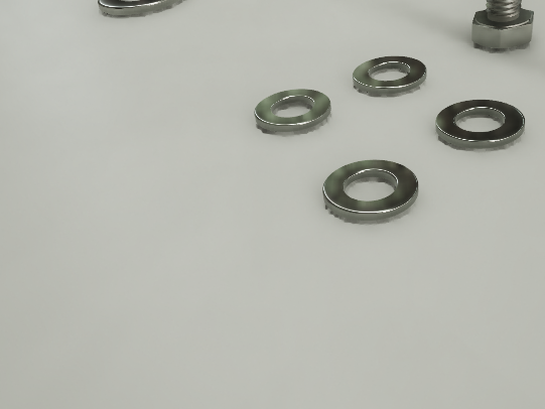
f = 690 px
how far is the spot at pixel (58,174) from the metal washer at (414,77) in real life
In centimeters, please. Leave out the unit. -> 9.4
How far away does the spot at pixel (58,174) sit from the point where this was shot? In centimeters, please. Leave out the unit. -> 17.0
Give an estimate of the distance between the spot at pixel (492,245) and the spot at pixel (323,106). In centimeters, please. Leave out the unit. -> 6.3
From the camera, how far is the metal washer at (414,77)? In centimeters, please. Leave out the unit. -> 17.9
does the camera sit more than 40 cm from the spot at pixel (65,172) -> no
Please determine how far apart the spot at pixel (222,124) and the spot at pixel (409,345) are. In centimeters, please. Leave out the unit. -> 8.9
